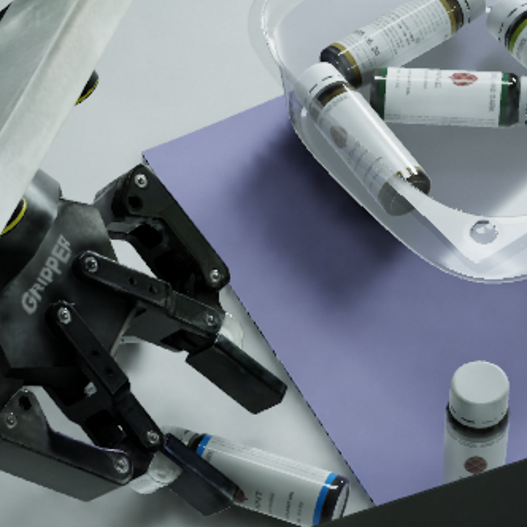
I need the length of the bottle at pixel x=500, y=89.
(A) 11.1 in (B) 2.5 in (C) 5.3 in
(B)
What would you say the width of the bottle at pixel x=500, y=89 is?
0.9 in
